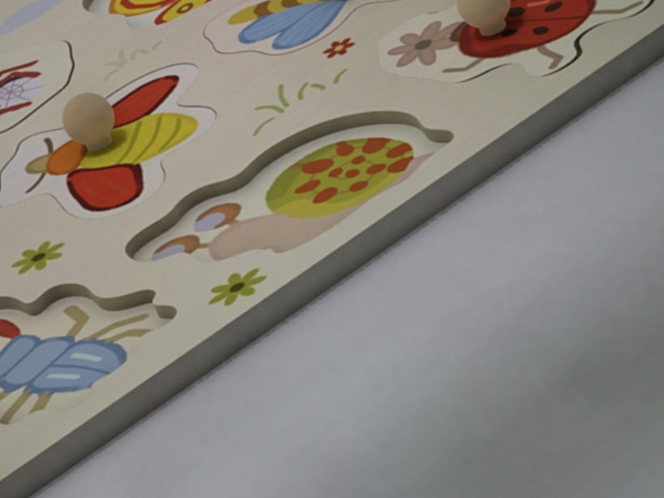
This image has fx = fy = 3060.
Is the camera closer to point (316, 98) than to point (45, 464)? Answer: Nope
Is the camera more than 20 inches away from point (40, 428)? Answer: Yep
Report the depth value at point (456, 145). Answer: 26.0 inches
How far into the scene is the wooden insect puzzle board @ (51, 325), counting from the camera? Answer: 26.2 inches
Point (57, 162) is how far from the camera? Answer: 28.7 inches
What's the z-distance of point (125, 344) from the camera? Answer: 25.4 inches
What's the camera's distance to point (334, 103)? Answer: 27.6 inches
